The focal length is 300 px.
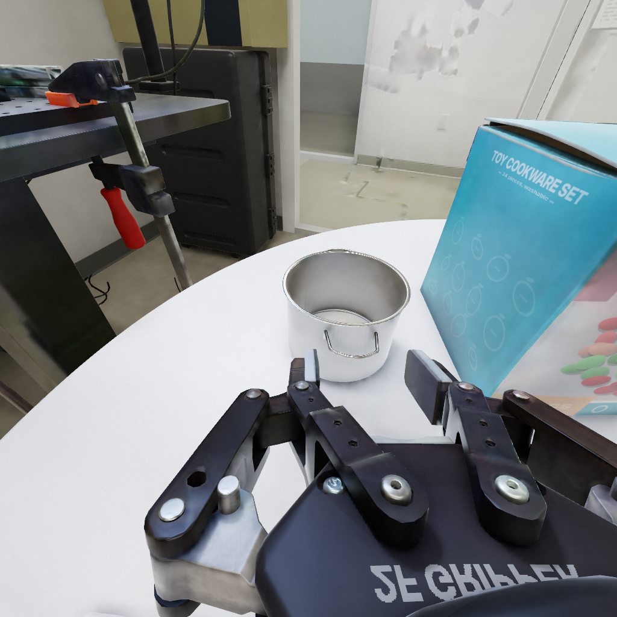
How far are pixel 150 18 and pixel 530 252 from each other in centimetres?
63.3

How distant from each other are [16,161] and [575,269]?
358 mm

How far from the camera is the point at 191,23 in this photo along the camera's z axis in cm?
117.3

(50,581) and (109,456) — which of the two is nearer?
(50,581)

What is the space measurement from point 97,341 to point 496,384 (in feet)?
1.491

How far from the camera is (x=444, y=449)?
0.088 m

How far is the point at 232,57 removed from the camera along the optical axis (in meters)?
1.081

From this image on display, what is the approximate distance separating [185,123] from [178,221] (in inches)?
55.98

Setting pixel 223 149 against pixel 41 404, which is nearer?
pixel 41 404

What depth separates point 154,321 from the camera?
284mm

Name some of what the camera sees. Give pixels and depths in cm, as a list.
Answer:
- steel pot (329, 286): 28.4 cm

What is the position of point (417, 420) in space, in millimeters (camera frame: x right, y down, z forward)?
(79, 81, 214)

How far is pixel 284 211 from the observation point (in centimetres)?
190.8

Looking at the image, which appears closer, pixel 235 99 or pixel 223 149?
pixel 235 99

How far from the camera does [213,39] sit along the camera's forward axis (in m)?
1.174

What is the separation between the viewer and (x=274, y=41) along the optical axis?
124.3 cm

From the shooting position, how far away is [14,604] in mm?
139

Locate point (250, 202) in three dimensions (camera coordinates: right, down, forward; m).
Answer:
(-0.282, -0.516, 1.441)
